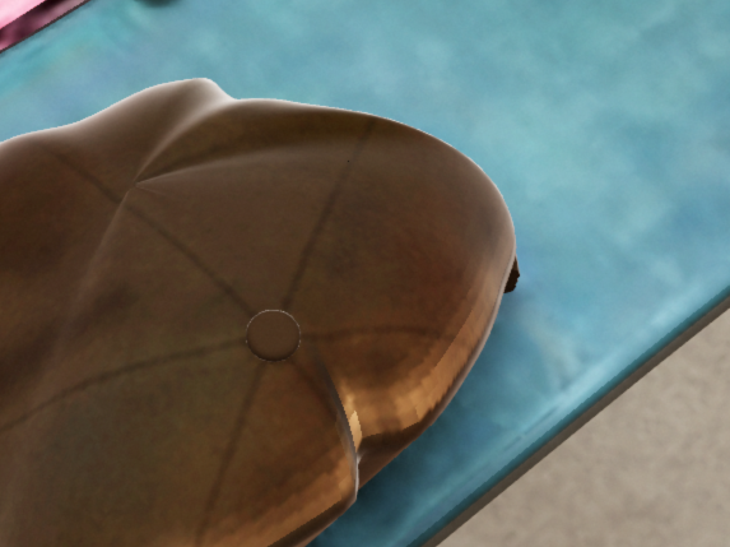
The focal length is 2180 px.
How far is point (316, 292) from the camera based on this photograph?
0.556 meters

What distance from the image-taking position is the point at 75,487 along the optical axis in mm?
542

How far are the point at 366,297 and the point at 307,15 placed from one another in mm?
185

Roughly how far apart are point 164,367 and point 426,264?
77 mm

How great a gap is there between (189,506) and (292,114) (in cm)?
12.5

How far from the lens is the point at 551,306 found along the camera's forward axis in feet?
2.233

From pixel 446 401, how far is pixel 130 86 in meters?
0.188

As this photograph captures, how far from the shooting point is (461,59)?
0.716 metres

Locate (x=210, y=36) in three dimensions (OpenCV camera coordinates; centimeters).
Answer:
(-5.0, -7.7, 71.1)

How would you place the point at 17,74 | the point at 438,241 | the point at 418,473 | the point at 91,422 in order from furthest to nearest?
the point at 17,74
the point at 418,473
the point at 438,241
the point at 91,422

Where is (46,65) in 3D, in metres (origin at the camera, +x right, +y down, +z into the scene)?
(-0.102, -0.067, 0.702)

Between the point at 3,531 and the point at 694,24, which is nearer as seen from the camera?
the point at 3,531

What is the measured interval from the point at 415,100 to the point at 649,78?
0.078 metres

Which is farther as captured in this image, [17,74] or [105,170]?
[17,74]

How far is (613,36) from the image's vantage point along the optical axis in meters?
0.724

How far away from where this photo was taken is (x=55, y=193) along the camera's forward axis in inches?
23.34

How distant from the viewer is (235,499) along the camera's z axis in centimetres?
53.9

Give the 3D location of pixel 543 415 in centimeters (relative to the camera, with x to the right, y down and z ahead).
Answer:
(5.5, 4.3, 66.5)

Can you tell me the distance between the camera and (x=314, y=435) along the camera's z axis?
54.4 centimetres

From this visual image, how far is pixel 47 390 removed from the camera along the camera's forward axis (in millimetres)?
560

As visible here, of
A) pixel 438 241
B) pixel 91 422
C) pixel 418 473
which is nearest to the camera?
pixel 91 422

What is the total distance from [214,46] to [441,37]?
7.5cm

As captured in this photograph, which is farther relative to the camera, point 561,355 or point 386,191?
point 561,355
